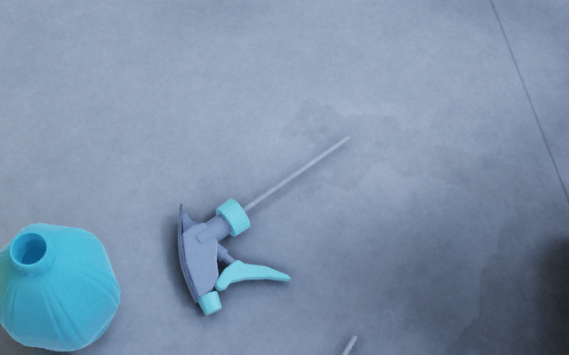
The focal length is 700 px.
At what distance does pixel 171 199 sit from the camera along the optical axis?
59.6 cm

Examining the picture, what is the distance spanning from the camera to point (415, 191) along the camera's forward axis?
625mm

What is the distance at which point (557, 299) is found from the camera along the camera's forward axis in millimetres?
596

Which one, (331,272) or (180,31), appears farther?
(180,31)

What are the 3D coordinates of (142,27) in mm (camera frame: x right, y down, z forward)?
(-135, -143, 666)

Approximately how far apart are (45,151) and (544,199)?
0.45 meters

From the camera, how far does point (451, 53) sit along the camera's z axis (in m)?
0.69

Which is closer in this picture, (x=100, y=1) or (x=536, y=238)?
(x=536, y=238)

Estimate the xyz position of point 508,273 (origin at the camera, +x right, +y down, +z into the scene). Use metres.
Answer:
(0.192, 0.083, 0.601)

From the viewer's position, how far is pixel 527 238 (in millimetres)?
617

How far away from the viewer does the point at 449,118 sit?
0.66 meters

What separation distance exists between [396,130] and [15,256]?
14.17 inches

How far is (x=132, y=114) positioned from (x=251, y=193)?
0.427 feet

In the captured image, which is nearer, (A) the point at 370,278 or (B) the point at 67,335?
(B) the point at 67,335

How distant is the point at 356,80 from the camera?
0.67m

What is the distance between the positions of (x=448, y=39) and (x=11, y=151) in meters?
0.43

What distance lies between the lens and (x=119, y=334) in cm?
54.5
